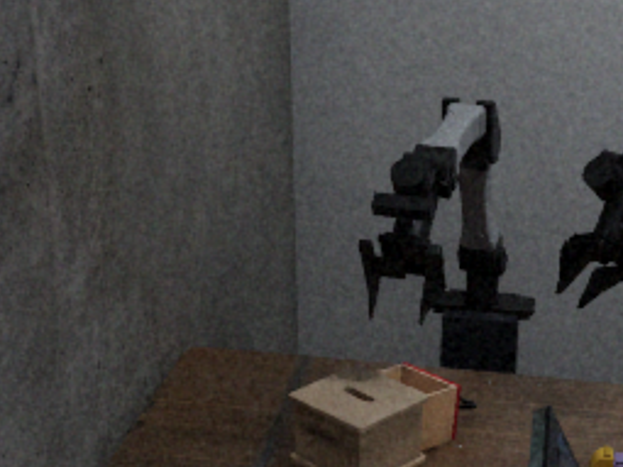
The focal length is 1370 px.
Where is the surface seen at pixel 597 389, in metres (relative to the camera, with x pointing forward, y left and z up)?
(2.297, -0.475, -0.260)

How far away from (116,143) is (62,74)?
0.234 meters

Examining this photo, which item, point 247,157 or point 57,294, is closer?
point 57,294

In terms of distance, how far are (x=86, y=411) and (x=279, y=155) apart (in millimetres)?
1201

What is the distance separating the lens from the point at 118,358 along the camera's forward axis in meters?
2.096

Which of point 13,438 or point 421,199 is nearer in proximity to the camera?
point 13,438

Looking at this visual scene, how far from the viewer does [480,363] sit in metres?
2.603

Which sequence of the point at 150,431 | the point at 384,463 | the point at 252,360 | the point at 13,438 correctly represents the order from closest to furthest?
the point at 13,438 < the point at 384,463 < the point at 150,431 < the point at 252,360

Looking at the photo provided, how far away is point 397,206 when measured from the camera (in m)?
2.027

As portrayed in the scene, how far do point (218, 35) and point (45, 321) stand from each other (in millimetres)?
894

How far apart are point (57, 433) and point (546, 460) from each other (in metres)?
0.793

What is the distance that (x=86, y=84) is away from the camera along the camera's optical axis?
1.904 meters

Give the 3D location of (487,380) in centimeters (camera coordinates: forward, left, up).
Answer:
(233.0, -29.7, -24.8)

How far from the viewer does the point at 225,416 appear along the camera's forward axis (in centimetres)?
220.2

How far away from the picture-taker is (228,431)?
2.156m

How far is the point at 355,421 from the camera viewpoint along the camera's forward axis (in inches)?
76.80

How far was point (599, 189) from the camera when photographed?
85.31 inches

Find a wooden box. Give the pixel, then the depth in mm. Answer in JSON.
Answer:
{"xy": [328, 441], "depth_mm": 2002}
